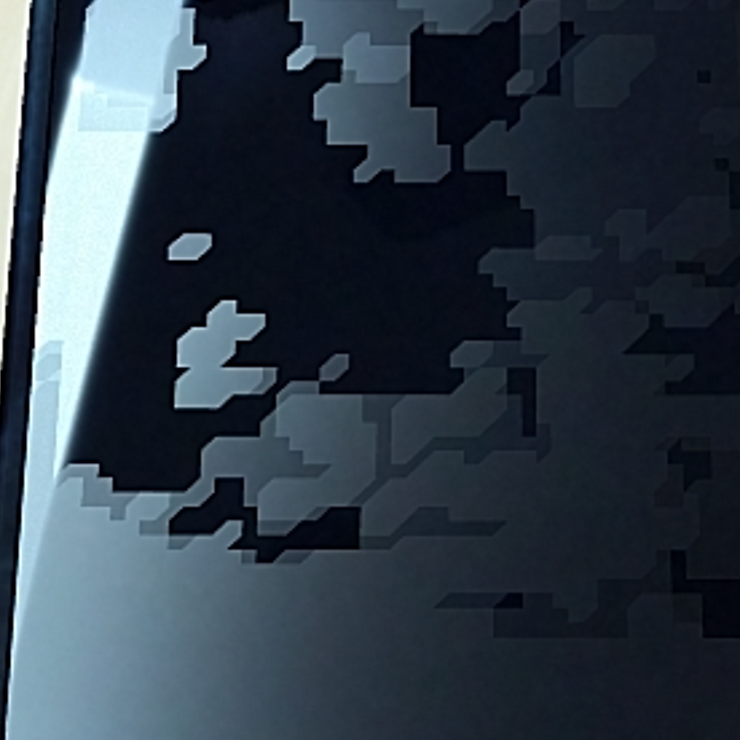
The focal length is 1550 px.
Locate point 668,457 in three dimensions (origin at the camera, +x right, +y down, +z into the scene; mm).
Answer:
(21, 6, 105)

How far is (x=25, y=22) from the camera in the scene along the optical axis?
0.600 feet

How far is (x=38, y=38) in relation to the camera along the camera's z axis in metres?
0.118

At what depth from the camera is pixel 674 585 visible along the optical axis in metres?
0.102

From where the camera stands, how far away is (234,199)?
114 millimetres

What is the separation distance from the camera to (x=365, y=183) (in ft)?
0.372

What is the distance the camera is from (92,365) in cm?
11.0

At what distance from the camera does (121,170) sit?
115 millimetres

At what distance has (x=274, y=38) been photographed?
118 mm

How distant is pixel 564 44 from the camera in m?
0.116
